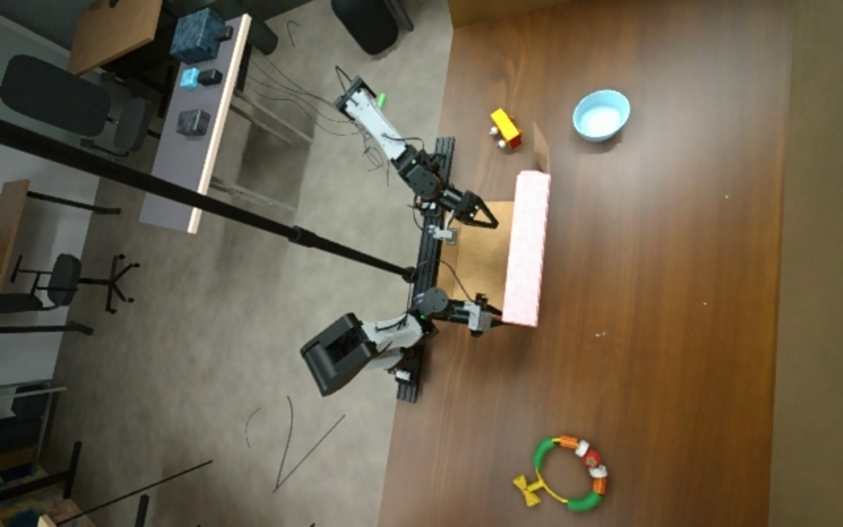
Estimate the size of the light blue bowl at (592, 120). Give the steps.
Actual span ≈ 11.7 cm
Opposite edges: (584, 98), (617, 131)
Apparent span = √((617 − 584)² + (131 − 98)²) = 47 px
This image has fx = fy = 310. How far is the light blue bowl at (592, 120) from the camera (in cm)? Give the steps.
Distance = focal length × actual span ÷ apparent span = 310 × 11.7 ÷ 47 = 77.2 cm
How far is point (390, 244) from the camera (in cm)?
193.8
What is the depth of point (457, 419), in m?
0.848
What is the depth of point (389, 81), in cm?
213.6
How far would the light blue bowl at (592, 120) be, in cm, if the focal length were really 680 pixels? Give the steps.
Distance = focal length × actual span ÷ apparent span = 680 × 11.7 ÷ 47 = 169.3 cm
